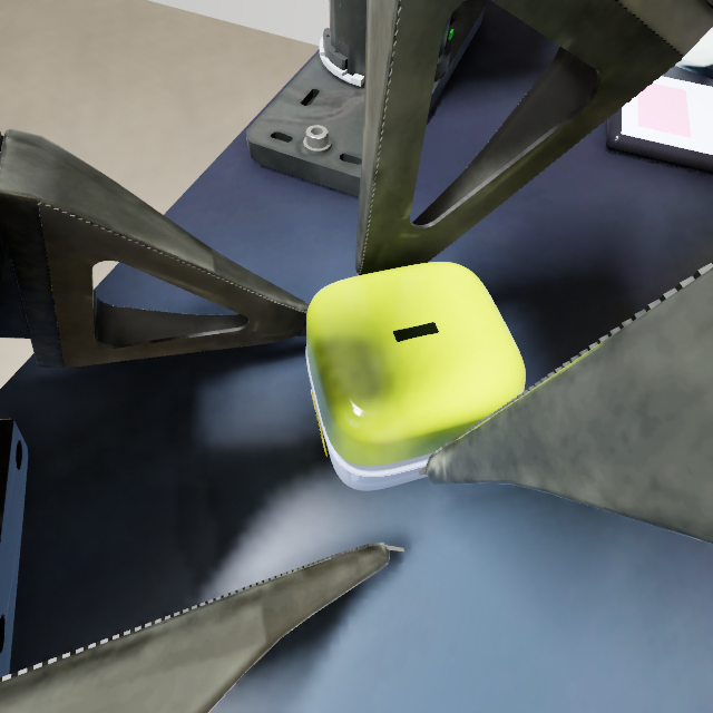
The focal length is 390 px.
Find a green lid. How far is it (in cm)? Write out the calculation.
Position in the image: (392, 325)
Edges: (313, 385), (511, 335)
Apparent size = √((511 − 313)² + (385 − 335)²) = 204 px
True size ≈ 4.3 cm
Depth = focal length × true size / apparent size = 390 × 4.3 / 204 = 8.2 cm
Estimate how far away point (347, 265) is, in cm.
16.1
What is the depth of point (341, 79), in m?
0.20
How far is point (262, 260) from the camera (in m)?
0.16
